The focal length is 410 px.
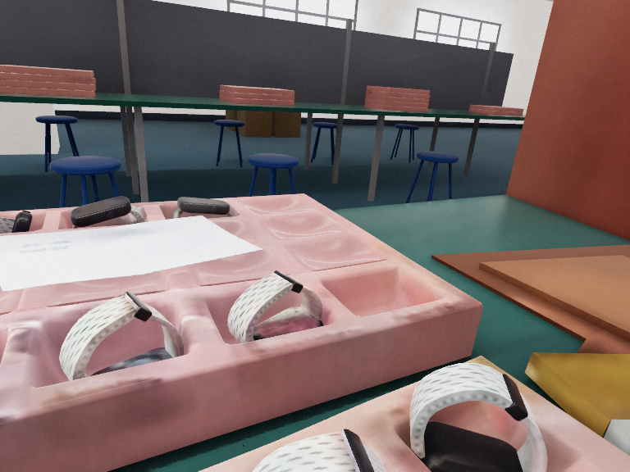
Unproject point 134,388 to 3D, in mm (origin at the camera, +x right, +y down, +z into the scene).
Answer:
(-84, 72, 192)

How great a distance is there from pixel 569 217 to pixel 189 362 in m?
0.695

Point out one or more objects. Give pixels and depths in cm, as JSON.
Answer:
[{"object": "white paper sheet", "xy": [120, 257], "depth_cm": 30.9}, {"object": "watch", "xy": [131, 309], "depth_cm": 20.8}]

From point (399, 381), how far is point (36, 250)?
28.5 centimetres

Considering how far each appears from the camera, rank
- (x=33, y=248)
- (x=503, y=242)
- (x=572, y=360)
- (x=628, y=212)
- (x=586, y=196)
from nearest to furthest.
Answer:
1. (x=572, y=360)
2. (x=33, y=248)
3. (x=503, y=242)
4. (x=628, y=212)
5. (x=586, y=196)

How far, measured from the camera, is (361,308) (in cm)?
33.4

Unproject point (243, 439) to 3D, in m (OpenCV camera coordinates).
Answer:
(-0.039, 0.112, 0.224)

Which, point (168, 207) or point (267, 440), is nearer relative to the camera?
point (267, 440)

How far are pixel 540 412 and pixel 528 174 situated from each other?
2.129ft

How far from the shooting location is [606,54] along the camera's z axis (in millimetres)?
618

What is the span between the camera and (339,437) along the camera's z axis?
150mm

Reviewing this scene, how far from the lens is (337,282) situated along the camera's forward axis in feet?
1.048

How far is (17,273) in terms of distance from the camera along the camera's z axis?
0.274 metres

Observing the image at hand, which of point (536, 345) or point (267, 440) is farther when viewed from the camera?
point (536, 345)

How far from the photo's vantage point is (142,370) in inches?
7.90

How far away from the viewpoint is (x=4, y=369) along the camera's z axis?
0.634 ft

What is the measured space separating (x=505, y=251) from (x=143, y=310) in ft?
1.449

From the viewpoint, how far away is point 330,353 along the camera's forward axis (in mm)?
242
